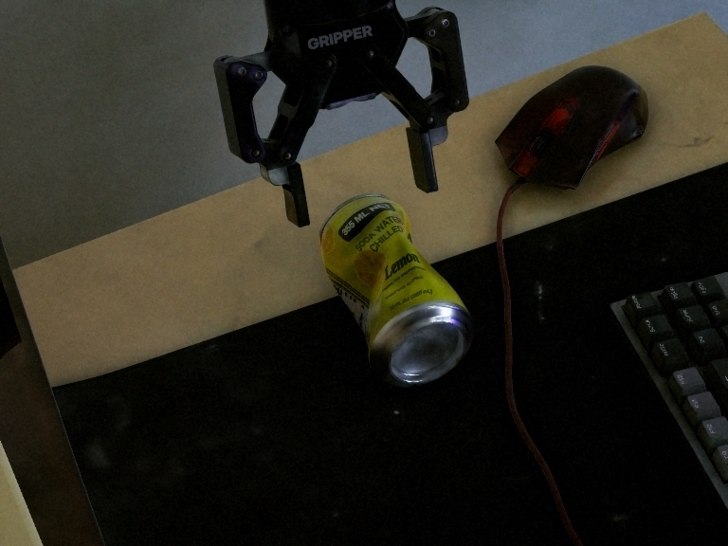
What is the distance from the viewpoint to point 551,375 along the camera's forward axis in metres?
1.167

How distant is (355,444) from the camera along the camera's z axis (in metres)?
1.144

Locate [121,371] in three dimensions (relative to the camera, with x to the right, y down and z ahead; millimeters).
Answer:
(-150, 61, 1193)

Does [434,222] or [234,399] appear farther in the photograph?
[434,222]

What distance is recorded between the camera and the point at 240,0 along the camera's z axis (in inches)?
63.94

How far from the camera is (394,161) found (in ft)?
4.261

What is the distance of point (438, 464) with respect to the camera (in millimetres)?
1130

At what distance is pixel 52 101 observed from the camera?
161.7 centimetres

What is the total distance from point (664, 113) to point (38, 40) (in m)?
0.539

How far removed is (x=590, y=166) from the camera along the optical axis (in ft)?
4.180

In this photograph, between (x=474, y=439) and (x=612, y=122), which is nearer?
(x=474, y=439)

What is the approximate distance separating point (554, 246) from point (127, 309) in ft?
0.903

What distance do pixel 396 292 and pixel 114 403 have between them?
0.191 m

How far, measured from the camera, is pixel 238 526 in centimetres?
111.2

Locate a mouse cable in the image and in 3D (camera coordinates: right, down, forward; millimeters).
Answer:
[499, 238], at (87, -22, 1236)

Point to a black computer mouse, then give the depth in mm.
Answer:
(571, 125), 1262 mm

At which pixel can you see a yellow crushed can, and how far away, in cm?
(386, 302), 112.7 cm

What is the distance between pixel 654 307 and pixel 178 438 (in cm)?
29.5

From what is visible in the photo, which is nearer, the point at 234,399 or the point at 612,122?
the point at 234,399

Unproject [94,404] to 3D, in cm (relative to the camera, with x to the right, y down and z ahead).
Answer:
(-16.4, 8.0, 117.5)
